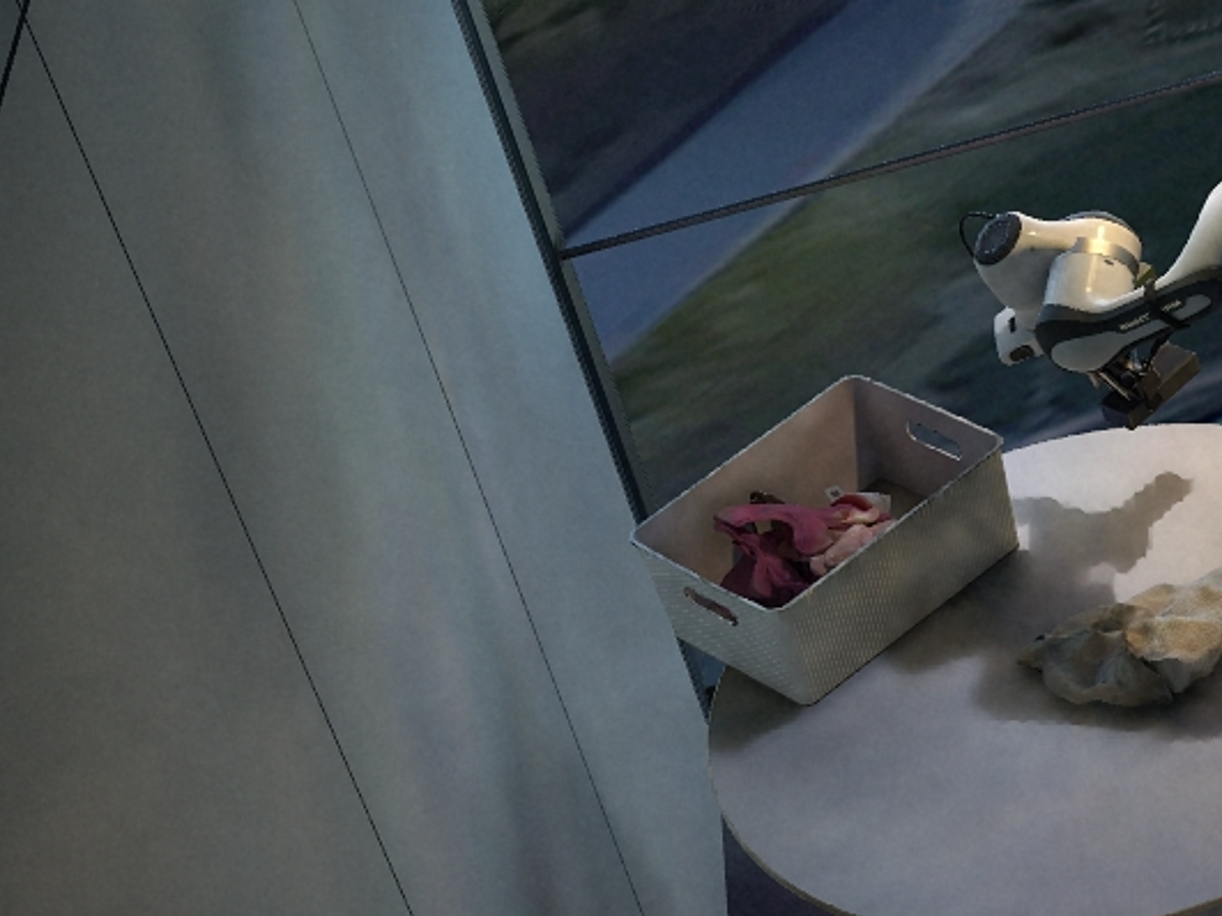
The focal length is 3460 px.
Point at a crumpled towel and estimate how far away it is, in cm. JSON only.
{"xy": [1126, 631], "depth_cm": 399.4}
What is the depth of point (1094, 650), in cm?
397.1
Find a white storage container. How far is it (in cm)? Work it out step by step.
Position in the image: (834, 615)
Edge pixels: (688, 643), (978, 426)
Apparent size = √((978 - 688)² + (643 - 426)²) = 362 px
True size ≈ 44.1 cm
Depth = focal length × true size / apparent size = 3460 × 44.1 / 362 = 421.5 cm
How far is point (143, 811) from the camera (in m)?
2.626
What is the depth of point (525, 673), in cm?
430.2
